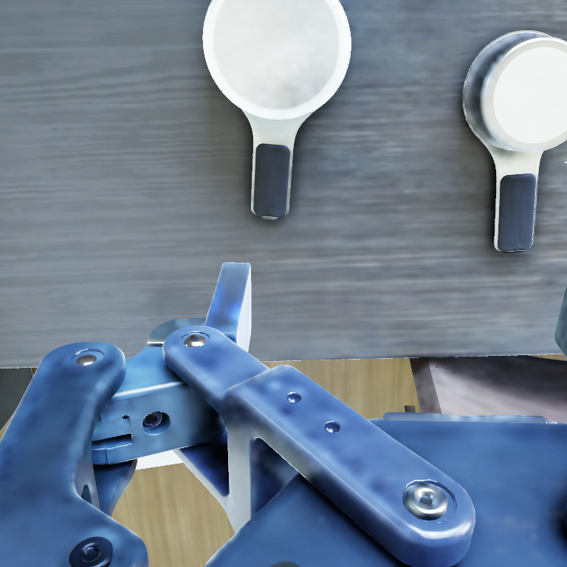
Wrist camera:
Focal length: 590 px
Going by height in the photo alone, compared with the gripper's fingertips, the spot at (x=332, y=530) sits lower.
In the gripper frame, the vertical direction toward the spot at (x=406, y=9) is up.
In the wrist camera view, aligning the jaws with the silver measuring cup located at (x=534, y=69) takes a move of 0.102 meters to the right and 0.037 meters up.
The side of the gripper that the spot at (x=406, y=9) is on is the right.
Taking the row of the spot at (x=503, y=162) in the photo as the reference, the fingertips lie below it.
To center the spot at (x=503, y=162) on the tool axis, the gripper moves 0.099 meters to the right and 0.023 meters down.
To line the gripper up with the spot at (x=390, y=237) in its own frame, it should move 0.027 meters to the right and 0.076 meters down.
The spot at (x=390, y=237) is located 0.239 meters from the end effector's fingertips.
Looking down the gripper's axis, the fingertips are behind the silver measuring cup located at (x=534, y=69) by 0.198 meters.
